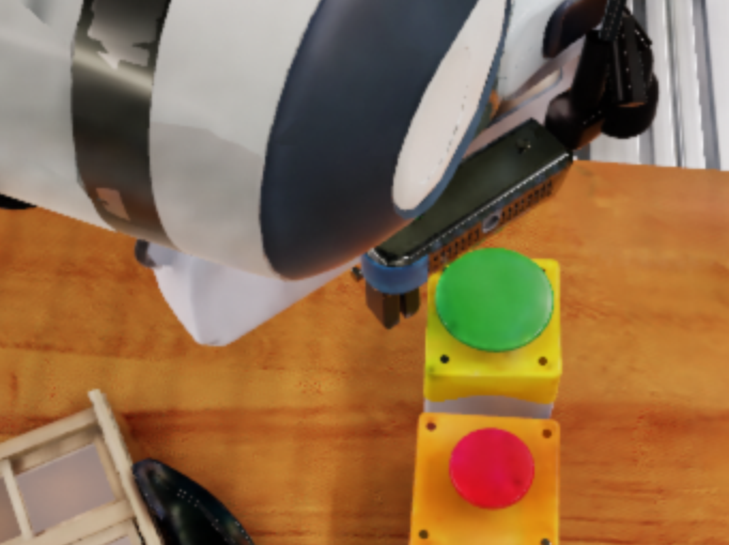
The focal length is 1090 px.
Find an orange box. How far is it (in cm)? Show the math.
Position in the image: (486, 520)
Edges: (412, 499), (557, 509)
Apparent size = √((557 - 412)² + (509 - 499)²) = 145 px
Real size ≈ 6.9 cm
Distance = focal length · real size / apparent size = 1090 · 6.9 / 145 = 51.9 cm
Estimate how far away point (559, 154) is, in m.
0.380
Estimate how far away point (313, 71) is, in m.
0.214
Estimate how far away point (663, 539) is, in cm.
57.9
